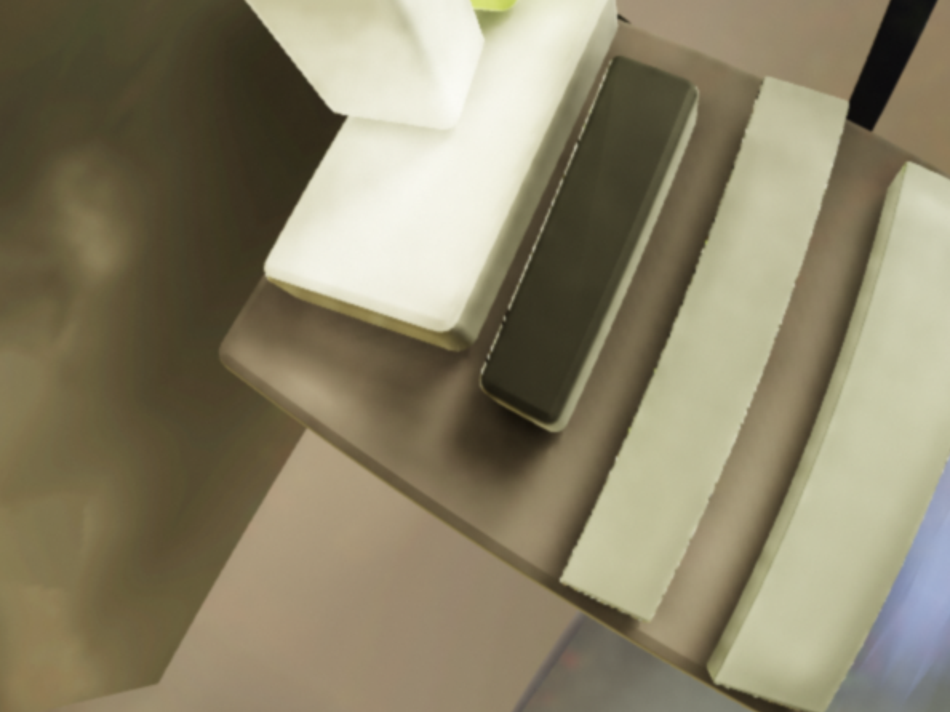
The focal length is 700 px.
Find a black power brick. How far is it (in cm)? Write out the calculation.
Location: (565, 322)
Edges: (544, 224), (637, 263)
Size in pixels = √((637 - 544)² + (263 - 224)²) = 101 px
True size ≈ 3.0 cm
Depth = focal length × true size / size in pixels = 700 × 3.0 / 101 = 20.8 cm
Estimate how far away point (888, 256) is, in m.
0.175
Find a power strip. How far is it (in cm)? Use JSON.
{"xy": [405, 236], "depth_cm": 20.7}
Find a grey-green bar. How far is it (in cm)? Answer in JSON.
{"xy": [771, 202], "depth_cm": 18.8}
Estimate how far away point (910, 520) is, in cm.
15.7
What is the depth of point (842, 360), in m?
0.183
